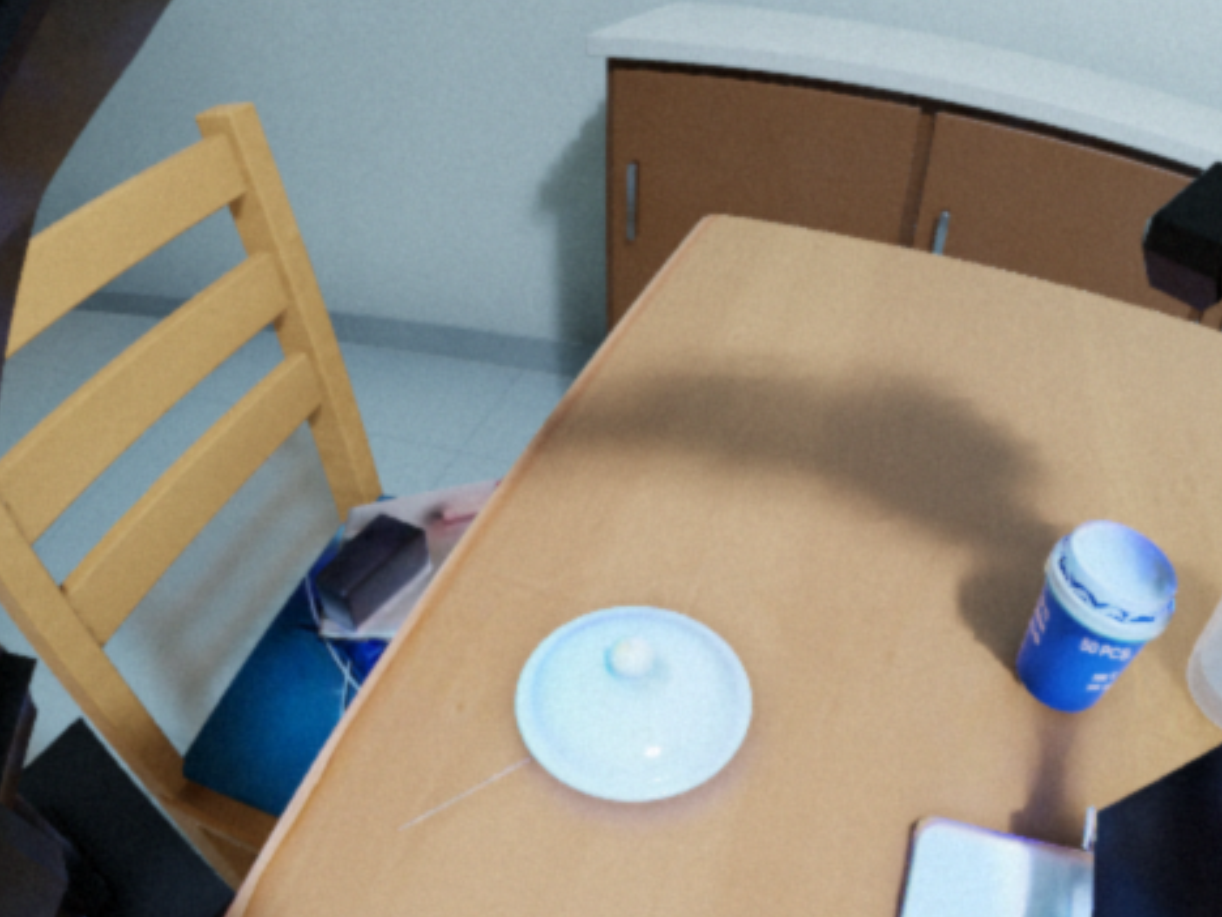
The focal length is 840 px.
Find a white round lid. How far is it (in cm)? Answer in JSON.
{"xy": [588, 724], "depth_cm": 32.4}
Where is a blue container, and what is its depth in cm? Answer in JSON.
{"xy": [1066, 654], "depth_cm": 34.0}
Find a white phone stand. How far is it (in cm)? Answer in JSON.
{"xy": [1017, 902], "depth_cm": 29.0}
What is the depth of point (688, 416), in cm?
51.1
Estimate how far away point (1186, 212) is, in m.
0.25
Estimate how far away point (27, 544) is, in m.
0.45
